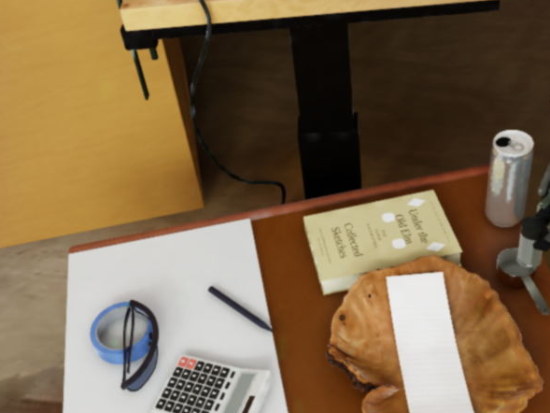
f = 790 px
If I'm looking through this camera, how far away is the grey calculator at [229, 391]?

Roughly 1035 millimeters

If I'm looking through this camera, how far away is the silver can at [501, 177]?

Roughly 1138 millimeters

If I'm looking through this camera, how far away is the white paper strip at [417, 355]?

Roughly 1056 millimeters

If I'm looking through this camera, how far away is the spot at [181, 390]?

Roughly 1047 millimeters

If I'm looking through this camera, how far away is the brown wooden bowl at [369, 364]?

Roughly 1053 millimeters

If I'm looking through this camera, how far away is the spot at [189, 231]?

Roughly 1273 millimeters

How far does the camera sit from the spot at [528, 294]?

Roughly 1121 millimeters

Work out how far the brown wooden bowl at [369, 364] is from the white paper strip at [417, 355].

Roughly 66 millimeters

